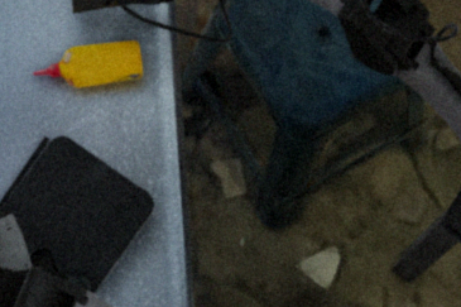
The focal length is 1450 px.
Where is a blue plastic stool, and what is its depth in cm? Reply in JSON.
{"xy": [299, 72], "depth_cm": 241.3}
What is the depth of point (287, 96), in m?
2.398
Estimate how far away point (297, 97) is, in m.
2.398
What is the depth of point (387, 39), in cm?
180.8
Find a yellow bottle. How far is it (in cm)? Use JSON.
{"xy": [107, 70], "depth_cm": 210.2}
